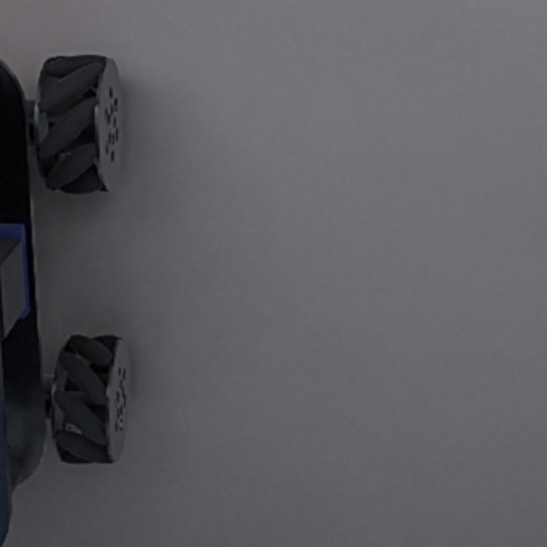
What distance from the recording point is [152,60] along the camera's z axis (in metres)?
1.033

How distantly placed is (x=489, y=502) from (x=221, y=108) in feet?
1.966

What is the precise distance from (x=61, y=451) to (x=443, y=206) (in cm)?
50.1

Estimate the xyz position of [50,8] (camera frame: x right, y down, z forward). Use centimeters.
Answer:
(-23.8, -28.3, 101.5)

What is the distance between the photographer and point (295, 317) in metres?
1.142

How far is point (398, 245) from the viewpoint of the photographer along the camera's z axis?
3.629 ft

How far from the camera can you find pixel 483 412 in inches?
46.59

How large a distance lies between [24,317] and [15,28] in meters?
0.310

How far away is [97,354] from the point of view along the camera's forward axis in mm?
1049

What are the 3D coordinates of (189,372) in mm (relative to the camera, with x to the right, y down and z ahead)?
(-101, 118, 1170)

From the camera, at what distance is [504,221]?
3.586 ft

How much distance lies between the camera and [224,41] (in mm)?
1024

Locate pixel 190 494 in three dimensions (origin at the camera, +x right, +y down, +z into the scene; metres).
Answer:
(-0.104, 0.276, 1.233)

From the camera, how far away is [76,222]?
3.618ft

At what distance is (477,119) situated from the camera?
105.1 cm
